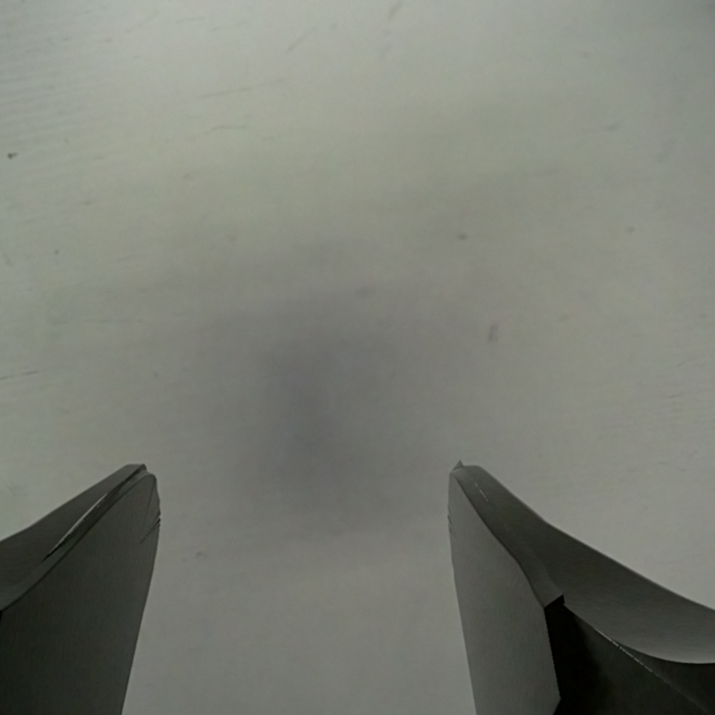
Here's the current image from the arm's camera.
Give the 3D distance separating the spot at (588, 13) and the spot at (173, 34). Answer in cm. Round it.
13 cm
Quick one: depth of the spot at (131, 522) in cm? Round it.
13 cm
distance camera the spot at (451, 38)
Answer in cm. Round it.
25 cm
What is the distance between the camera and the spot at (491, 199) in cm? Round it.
27 cm
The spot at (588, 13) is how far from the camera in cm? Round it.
25 cm
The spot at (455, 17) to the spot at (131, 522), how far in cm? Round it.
19 cm
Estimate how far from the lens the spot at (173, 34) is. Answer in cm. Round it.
25 cm
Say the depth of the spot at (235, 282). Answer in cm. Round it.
27 cm
